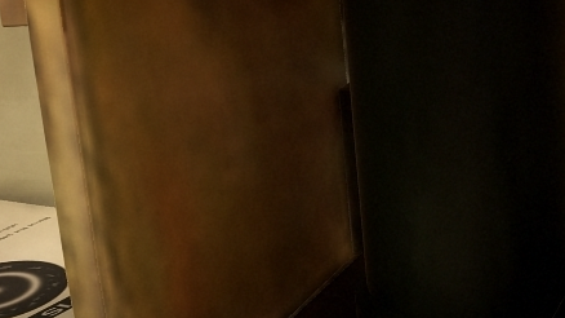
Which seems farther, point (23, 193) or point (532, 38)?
point (23, 193)

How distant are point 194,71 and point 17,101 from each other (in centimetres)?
17.7

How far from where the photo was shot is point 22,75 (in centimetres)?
41.4

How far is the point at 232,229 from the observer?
0.911 feet

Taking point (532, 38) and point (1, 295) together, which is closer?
point (532, 38)

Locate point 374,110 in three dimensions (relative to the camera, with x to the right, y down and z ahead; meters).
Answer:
(0.020, -0.010, 0.243)

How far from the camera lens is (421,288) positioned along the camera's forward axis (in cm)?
24.7

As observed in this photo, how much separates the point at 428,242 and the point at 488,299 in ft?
0.059

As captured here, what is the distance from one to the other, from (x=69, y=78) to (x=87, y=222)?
0.030 metres

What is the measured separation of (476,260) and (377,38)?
52mm

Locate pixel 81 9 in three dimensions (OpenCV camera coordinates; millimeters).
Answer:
(-40, -30, 226)

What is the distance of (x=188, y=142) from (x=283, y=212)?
0.155 ft

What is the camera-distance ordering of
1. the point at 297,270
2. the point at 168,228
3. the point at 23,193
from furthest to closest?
the point at 23,193, the point at 297,270, the point at 168,228

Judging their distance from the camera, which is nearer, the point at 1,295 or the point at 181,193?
the point at 181,193

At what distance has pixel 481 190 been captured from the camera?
236 millimetres

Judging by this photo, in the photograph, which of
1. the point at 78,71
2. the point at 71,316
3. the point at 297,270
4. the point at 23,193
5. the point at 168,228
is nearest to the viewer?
the point at 78,71

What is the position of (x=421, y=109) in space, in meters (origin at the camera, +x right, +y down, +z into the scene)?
(0.029, -0.010, 0.234)

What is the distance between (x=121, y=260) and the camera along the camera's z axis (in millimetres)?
242

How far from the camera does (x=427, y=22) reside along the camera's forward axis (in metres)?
0.228

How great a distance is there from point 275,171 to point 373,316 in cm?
5.4

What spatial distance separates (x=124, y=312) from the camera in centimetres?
24.3

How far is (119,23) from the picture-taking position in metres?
0.236

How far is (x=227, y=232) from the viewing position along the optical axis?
27.6 centimetres
